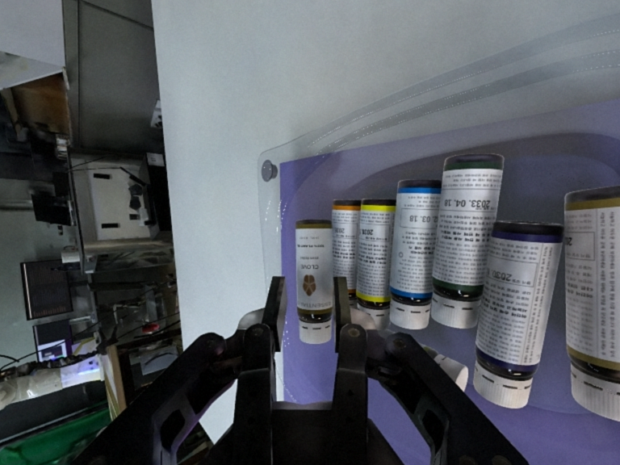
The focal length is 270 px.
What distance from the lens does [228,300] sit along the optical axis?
37.8 centimetres

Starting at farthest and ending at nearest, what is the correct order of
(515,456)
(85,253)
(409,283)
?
(85,253) → (409,283) → (515,456)

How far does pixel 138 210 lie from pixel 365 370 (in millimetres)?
1813

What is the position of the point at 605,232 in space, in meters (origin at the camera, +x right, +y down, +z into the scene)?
(0.094, 0.000, 0.084)

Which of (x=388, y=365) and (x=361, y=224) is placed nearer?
(x=388, y=365)

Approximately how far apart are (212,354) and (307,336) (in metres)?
0.072

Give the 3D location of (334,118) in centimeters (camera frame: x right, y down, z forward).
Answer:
(1.9, -8.3, 20.9)

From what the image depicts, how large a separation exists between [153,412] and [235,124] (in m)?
0.298

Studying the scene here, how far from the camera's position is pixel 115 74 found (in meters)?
1.551

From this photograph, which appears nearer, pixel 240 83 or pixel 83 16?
pixel 240 83

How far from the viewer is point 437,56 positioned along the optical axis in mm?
151

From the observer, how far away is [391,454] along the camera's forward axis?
0.259ft

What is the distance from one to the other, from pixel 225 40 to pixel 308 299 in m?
0.313

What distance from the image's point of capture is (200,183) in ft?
1.372

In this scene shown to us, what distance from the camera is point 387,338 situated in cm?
11.3

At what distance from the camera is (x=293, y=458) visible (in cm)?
7.8

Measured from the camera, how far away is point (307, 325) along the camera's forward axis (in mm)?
168
